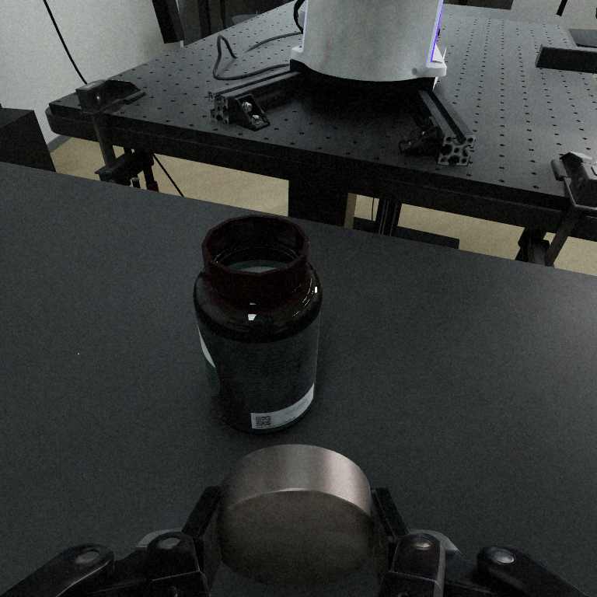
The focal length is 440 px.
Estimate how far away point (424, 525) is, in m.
0.22
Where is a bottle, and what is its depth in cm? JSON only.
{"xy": [260, 308], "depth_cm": 19.2}
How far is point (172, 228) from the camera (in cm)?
41.0
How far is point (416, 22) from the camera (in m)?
0.46
